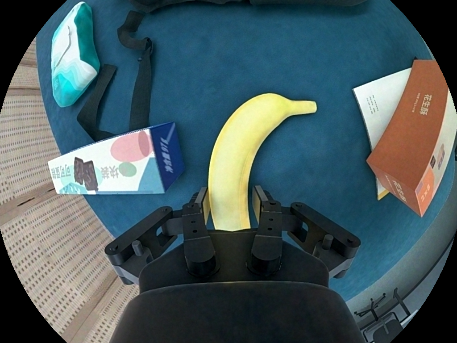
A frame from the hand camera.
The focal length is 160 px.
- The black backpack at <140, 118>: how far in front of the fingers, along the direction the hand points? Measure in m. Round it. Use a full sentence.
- Along the gripper's pointing direction, the black backpack at <140, 118> lies ahead of the fingertips by 0.02 m.
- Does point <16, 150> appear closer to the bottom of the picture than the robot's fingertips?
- No.
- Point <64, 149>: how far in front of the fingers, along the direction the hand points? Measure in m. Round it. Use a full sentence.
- Along the gripper's pointing direction, point <64, 149> lies ahead of the fingertips by 0.04 m.
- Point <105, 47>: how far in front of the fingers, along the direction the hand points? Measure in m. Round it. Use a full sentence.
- Along the gripper's pointing direction, point <105, 47> lies ahead of the fingertips by 0.03 m.
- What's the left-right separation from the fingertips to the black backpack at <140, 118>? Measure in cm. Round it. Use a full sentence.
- To line the gripper up with the black backpack at <140, 118>, it needs to move 10 cm to the left.
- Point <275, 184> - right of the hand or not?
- Yes.
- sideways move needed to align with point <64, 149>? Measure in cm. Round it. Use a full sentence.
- The lateral move that lines the hand up with point <64, 149> is 29 cm to the left.
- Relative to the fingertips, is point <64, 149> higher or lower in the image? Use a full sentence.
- Point <64, 149> is higher in the image.
